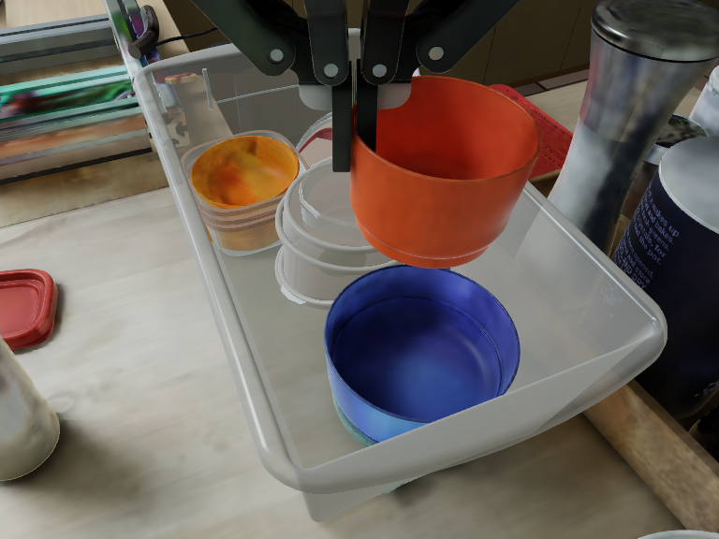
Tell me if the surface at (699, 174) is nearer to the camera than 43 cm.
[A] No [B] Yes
[B]
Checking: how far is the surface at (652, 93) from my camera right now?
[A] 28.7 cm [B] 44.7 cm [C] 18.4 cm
[A]
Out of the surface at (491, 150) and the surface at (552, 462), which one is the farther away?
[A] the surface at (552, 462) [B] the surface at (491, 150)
[A]
